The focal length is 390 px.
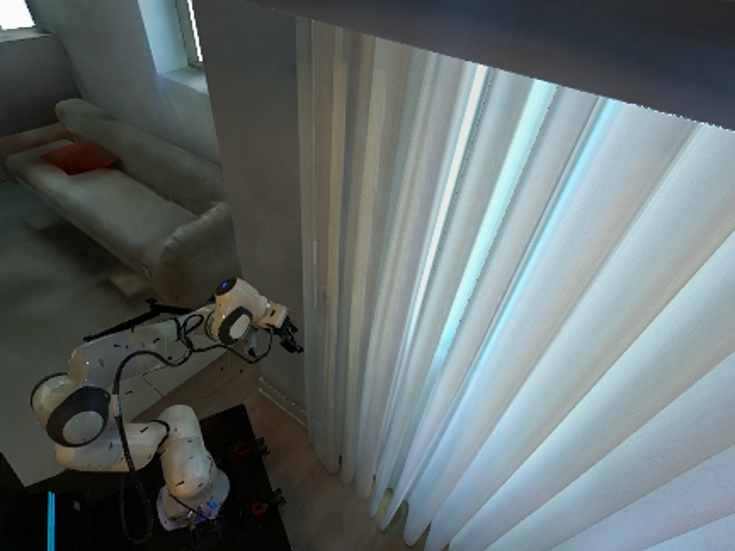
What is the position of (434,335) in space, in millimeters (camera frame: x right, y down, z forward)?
(166, 153, 986)

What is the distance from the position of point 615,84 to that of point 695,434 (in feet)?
2.083

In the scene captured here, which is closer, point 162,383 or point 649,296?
point 649,296

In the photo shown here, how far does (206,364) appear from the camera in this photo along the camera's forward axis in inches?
99.84

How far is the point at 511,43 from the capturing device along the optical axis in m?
0.483

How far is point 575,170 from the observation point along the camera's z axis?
75.8 cm

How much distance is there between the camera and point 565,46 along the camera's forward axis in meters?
0.455

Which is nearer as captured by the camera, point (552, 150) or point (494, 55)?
point (494, 55)

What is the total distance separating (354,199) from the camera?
104.1 cm

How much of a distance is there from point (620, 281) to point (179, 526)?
54.08 inches

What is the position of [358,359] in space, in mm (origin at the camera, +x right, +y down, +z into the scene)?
(-32, 267, 1230)

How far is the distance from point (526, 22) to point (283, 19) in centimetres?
67.9

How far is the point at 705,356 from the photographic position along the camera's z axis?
0.617 meters

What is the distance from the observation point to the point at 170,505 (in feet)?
3.801

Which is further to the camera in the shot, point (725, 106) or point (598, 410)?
point (598, 410)

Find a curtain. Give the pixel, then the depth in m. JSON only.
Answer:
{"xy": [327, 80], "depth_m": 0.818}

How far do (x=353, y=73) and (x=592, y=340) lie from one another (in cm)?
66.7

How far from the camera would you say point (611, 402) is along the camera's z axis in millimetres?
812
